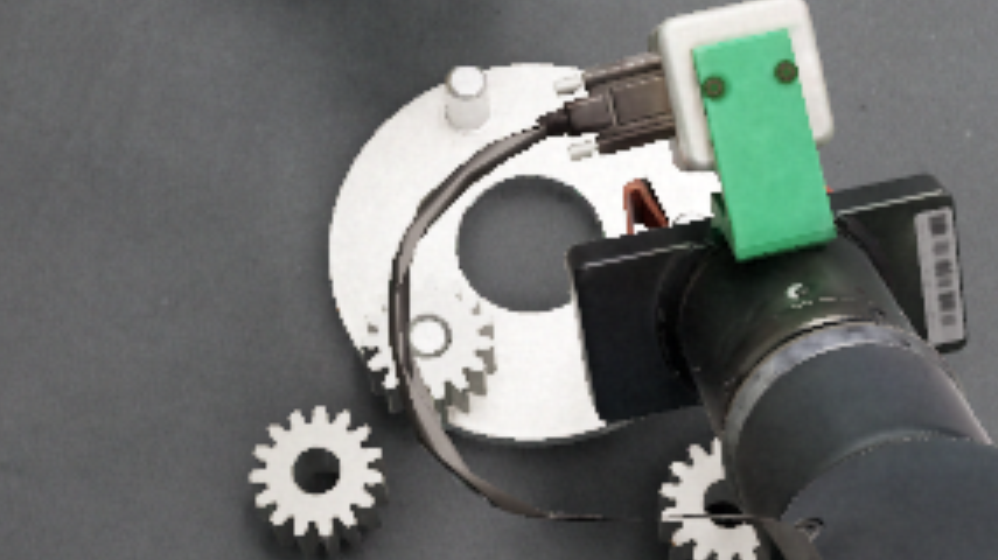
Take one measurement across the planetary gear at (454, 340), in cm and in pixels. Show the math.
Actual size ≈ 4.2 cm
Opposite edges: (445, 287), (468, 416)
Apparent size = √((468 - 445)² + (416 - 287)²) = 131 px
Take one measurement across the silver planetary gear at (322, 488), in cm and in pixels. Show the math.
Actual size ≈ 4.4 cm
Opposite edges: (296, 410), (339, 540)
Apparent size = √((339 - 296)² + (540 - 410)²) = 137 px
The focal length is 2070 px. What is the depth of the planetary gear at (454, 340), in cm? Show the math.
Distance = focal length × actual size / apparent size = 2070 × 4.2 / 131 = 66.4 cm
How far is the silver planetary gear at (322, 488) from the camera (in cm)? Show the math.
Distance = focal length × actual size / apparent size = 2070 × 4.4 / 137 = 66.5 cm
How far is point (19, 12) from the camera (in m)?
0.765
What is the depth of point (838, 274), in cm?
53.3
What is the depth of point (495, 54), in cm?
74.8
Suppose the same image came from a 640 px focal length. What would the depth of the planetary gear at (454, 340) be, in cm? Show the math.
Distance = focal length × actual size / apparent size = 640 × 4.2 / 131 = 20.5 cm
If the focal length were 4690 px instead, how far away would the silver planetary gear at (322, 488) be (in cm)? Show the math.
Distance = focal length × actual size / apparent size = 4690 × 4.4 / 137 = 150.6 cm
